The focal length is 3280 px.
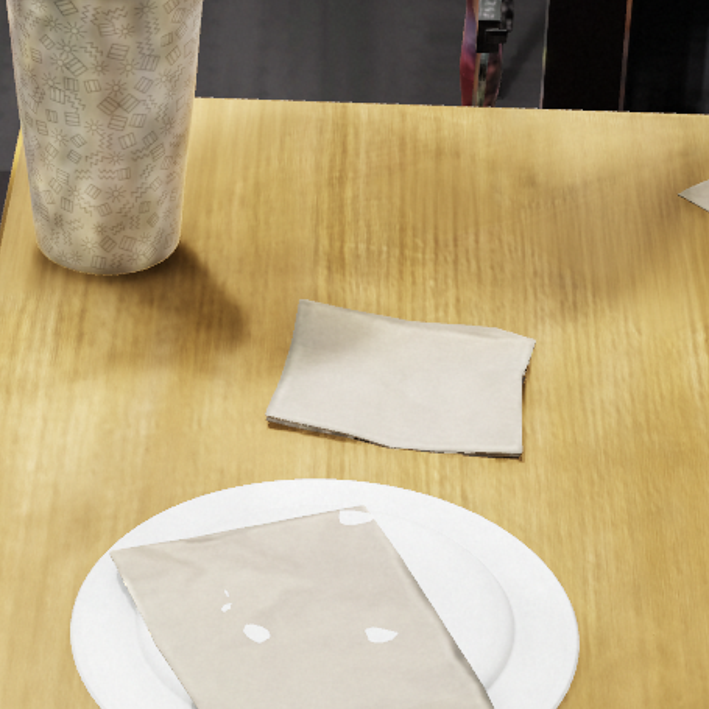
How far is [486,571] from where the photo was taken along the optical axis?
1.246m

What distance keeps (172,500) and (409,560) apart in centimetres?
10.6

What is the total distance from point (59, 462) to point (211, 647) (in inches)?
5.81

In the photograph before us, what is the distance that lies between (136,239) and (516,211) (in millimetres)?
183

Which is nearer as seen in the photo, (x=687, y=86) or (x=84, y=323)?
(x=84, y=323)

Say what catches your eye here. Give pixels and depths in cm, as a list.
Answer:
- mottled cup (83, 81): 136.9 cm
- brown napkin (306, 684): 118.2 cm
- white plate (452, 552): 125.3 cm

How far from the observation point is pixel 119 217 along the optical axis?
1.411 m

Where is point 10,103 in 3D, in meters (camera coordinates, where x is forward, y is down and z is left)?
(3.154, -0.242, 0.332)

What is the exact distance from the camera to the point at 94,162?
1.393 meters

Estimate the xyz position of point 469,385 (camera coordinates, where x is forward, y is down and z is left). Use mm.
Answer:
(1363, 13, -48)

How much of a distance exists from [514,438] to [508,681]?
0.157 metres

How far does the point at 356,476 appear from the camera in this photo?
4.307 ft

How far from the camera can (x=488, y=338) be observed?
139.8 cm

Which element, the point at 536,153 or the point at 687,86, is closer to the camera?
the point at 536,153

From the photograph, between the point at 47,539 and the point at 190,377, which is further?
the point at 190,377

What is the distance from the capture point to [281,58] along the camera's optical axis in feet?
10.645

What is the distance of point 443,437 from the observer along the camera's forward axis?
4.378 ft

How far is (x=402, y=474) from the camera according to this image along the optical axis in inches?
51.76
